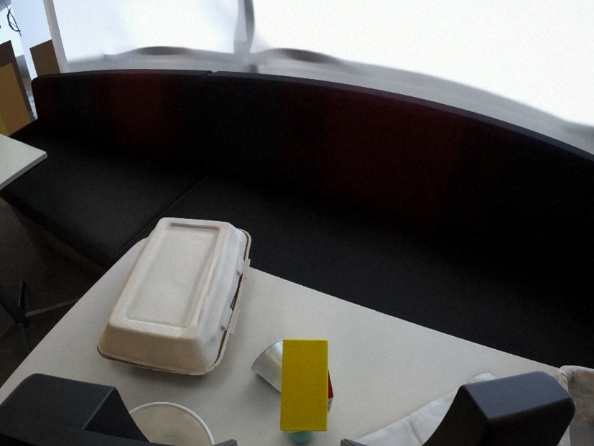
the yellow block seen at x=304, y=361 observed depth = 20.7 cm
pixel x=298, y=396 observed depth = 19.6 cm
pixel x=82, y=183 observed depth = 119.6 cm
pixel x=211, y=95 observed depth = 101.9 cm
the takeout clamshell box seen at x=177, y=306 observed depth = 35.2 cm
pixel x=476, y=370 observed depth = 36.3 cm
